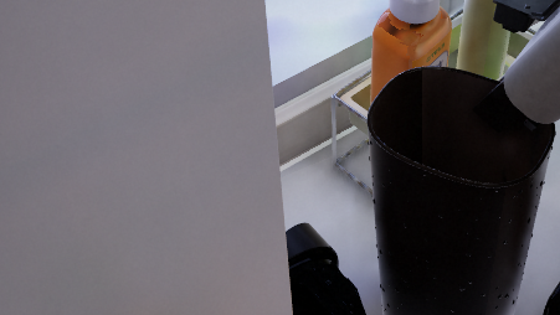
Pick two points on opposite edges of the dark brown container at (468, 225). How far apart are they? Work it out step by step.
Physical size ≈ 11.7 cm
Opposite edges: (373, 204), (530, 240)
Size in pixels = √((530 − 373)² + (240 − 204)²) = 161 px
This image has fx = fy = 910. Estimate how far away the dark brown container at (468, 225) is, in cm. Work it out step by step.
Depth = focal length × physical size ÷ size in pixels = 910 × 11.7 ÷ 161 = 66.1 cm
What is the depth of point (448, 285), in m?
0.67
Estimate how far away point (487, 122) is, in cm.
67.7
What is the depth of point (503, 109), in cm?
65.8
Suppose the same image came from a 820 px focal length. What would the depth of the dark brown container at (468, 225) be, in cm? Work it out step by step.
Depth = focal length × physical size ÷ size in pixels = 820 × 11.7 ÷ 161 = 59.6 cm
